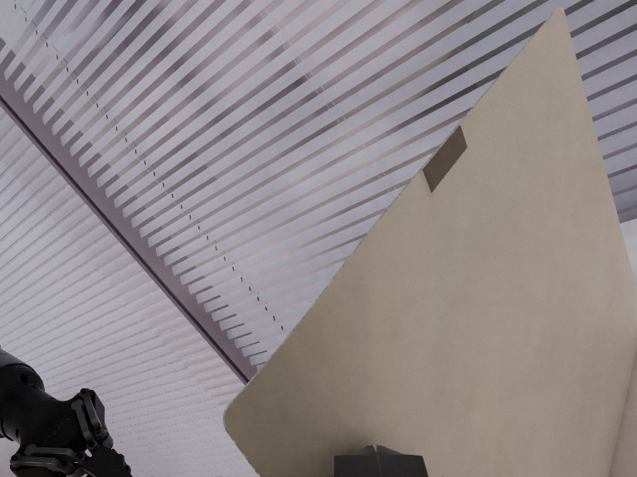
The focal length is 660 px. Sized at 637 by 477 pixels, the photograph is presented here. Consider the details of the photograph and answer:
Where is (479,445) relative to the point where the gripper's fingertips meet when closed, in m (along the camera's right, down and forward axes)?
(0.051, 0.016, 0.059)

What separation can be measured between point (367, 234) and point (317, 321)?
0.136 ft

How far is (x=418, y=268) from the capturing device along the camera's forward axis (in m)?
0.260

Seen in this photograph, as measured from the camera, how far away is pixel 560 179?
0.370 meters

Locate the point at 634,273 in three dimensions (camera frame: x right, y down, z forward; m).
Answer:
(0.304, 0.034, 0.640)

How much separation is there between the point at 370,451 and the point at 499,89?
191 mm

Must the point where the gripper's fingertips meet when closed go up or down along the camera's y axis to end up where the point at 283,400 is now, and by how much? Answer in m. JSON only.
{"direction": "up", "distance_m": 0.024}

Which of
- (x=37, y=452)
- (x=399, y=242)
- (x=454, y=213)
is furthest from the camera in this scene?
(x=37, y=452)

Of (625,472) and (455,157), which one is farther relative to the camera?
(625,472)

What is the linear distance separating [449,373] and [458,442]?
28 millimetres

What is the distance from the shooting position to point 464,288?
0.938ft

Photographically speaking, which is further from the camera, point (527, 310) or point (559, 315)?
point (559, 315)

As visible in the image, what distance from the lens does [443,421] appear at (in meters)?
0.263

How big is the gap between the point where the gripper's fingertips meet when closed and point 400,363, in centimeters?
3.5

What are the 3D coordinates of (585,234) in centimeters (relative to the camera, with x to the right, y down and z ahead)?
(16.0, -0.2, 39.8)

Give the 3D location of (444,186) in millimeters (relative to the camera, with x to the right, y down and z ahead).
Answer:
(52, -22, 277)

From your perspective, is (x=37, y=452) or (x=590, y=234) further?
(x=37, y=452)

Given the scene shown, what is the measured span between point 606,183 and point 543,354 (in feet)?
0.471

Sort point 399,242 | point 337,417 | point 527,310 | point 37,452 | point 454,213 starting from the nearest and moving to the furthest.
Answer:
1. point 337,417
2. point 399,242
3. point 454,213
4. point 527,310
5. point 37,452

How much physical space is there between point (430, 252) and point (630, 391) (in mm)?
248

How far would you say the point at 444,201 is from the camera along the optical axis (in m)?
0.276

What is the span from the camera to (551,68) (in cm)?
36.2

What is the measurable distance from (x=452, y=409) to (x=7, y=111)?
3.530 ft

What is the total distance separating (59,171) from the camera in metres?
1.161

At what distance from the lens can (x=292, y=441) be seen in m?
0.199

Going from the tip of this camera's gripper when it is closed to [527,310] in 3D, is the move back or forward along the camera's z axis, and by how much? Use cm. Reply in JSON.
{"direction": "forward", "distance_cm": 11.0}

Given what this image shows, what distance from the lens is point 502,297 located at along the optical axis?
31.4 centimetres
